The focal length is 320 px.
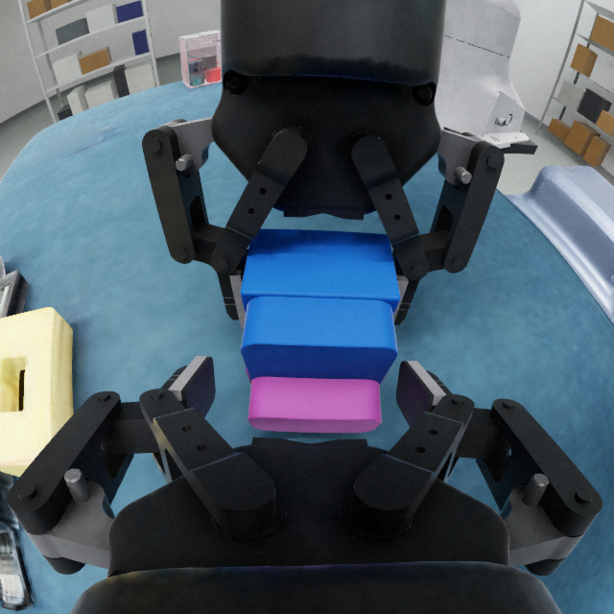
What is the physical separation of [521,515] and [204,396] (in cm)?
11.9

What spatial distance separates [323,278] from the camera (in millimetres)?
124

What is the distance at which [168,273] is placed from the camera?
23.1cm

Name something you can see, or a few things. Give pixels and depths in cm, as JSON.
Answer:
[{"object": "pink toy block", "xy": [282, 403], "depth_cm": 12.8}, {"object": "blue toy block", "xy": [337, 282], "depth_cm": 12.3}]

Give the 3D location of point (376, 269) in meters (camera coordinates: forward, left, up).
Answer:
(0.128, -0.029, 0.016)

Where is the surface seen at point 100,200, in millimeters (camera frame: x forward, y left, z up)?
(291, 232, 120)

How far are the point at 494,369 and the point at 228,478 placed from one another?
0.202m

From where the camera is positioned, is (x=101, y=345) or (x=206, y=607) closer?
(x=206, y=607)

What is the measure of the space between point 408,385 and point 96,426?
4.59 inches

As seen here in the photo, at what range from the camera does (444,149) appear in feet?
0.338

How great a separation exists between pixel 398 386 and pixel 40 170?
22.84 inches

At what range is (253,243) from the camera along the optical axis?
5.30 inches

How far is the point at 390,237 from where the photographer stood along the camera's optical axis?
0.382 feet

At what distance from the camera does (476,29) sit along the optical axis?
258 millimetres

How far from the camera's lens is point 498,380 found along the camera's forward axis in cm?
18.8

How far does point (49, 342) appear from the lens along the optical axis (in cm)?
16.1

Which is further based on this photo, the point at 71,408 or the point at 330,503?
the point at 71,408

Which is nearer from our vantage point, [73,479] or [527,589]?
[527,589]
